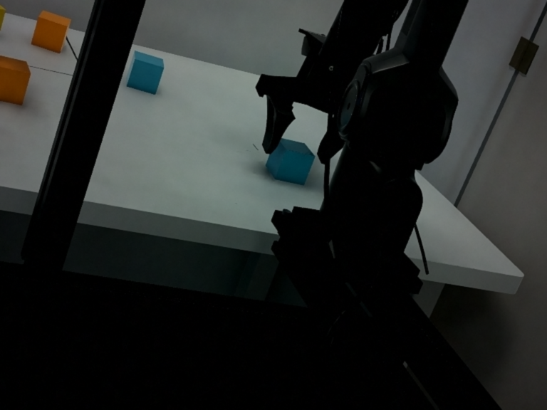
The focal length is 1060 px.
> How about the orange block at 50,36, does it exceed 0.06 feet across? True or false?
True
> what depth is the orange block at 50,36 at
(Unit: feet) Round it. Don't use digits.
Five feet
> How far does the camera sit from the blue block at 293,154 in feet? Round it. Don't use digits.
Four feet
